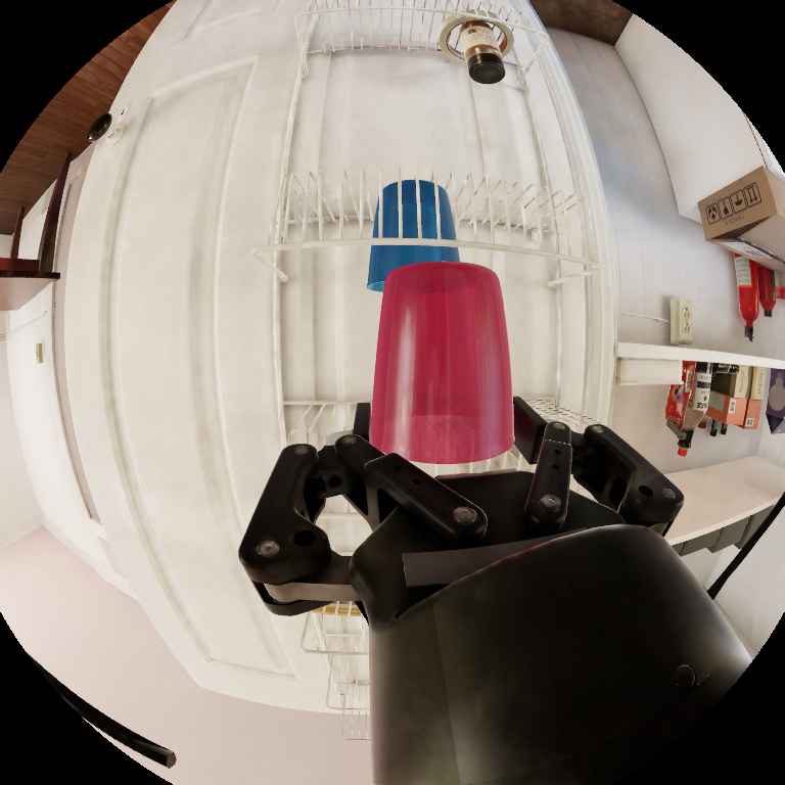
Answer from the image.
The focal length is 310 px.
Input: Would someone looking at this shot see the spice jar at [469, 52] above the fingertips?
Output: yes
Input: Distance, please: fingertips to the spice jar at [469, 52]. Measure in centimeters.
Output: 40.9
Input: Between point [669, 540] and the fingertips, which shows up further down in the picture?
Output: point [669, 540]
